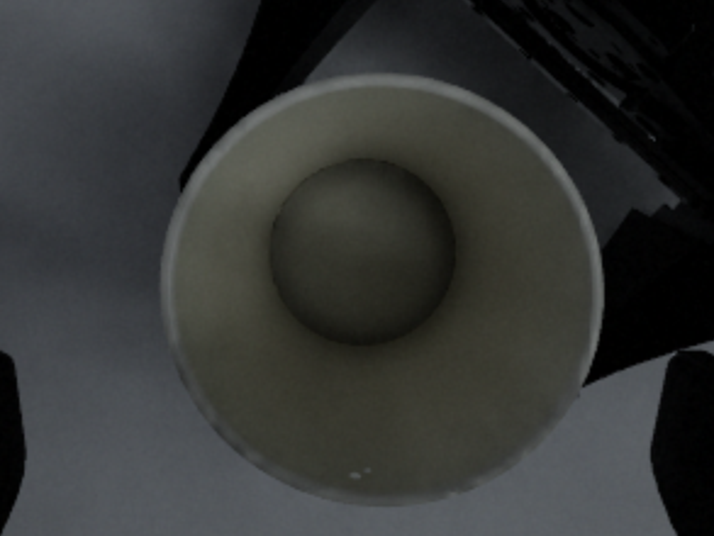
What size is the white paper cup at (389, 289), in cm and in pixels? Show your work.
True size ~ 7.8 cm
Opposite edges: (161, 289), (604, 289)
Apparent size = 604 - 161 = 443 px
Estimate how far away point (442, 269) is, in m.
0.21
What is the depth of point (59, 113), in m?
0.22
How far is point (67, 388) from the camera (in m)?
0.22
